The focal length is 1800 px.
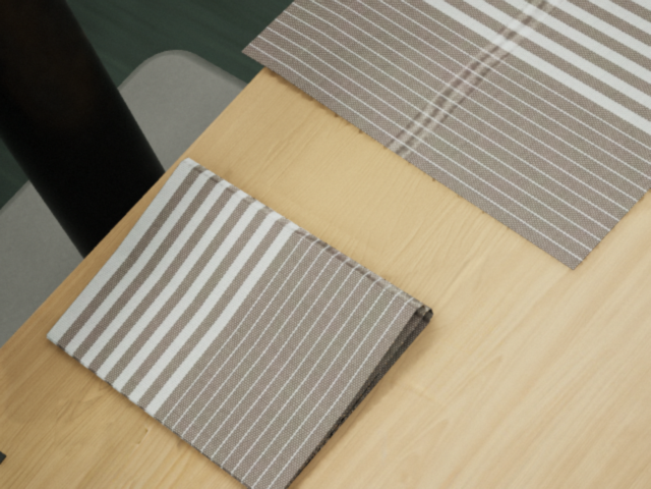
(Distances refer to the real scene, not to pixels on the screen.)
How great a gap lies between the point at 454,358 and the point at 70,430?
35.9 cm

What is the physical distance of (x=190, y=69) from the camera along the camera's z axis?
2.33m

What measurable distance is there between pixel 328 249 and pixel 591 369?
0.867ft

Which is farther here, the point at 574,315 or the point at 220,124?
the point at 220,124

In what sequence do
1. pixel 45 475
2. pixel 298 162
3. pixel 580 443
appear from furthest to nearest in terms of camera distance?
pixel 298 162, pixel 45 475, pixel 580 443

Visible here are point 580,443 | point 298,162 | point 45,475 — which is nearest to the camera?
point 580,443

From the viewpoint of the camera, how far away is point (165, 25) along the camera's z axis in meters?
2.75

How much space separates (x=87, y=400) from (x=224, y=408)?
141 millimetres

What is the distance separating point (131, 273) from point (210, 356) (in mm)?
129

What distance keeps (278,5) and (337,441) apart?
1.27m

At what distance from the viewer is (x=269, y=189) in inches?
68.39

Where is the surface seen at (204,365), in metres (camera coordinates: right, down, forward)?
(-0.109, 0.109, 1.629)

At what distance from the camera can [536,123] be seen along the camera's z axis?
5.553 ft

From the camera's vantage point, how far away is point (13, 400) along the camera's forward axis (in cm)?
168.2

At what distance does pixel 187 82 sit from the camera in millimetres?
2325

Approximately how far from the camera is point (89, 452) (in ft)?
5.34

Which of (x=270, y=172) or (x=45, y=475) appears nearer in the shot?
(x=45, y=475)

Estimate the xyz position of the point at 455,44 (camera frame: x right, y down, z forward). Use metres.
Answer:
(0.127, -0.196, 1.769)

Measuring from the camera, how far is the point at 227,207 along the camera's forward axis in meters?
1.69

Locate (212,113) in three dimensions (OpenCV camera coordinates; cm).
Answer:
(-14.4, -16.6, 228.6)

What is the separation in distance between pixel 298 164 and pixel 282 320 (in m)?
0.19

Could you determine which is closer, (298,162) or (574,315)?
(574,315)

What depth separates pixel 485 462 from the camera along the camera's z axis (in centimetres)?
152.0
